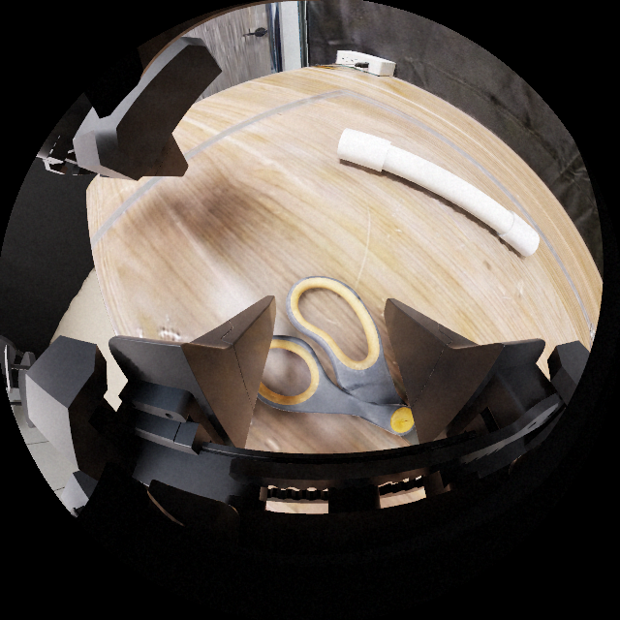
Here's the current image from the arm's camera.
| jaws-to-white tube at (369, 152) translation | right by 4 cm; up by 10 cm; forward by 11 cm |
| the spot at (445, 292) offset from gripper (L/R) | right by 9 cm |
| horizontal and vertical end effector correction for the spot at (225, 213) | left by 8 cm; up by 4 cm |
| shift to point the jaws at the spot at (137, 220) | left by 20 cm; up by 5 cm |
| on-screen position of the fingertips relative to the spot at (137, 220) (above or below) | below |
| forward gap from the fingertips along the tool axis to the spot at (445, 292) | 4 cm |
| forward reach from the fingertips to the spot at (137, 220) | 9 cm |
